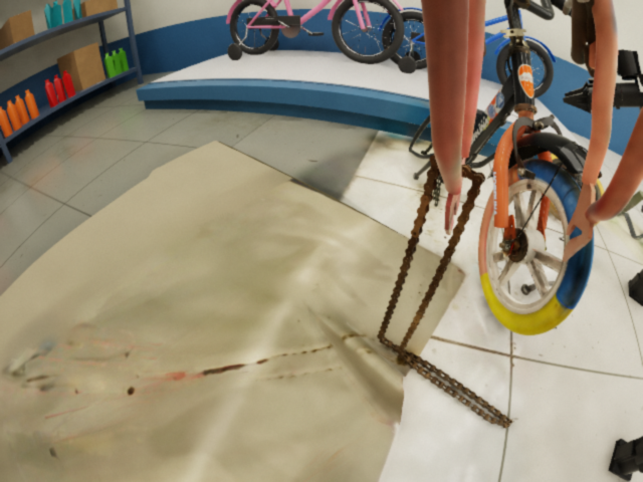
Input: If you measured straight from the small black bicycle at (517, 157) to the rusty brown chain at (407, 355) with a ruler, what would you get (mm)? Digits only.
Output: 331
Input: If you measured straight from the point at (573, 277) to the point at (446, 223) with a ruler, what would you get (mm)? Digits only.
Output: 211
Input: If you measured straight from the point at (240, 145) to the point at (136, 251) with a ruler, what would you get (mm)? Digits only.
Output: 494
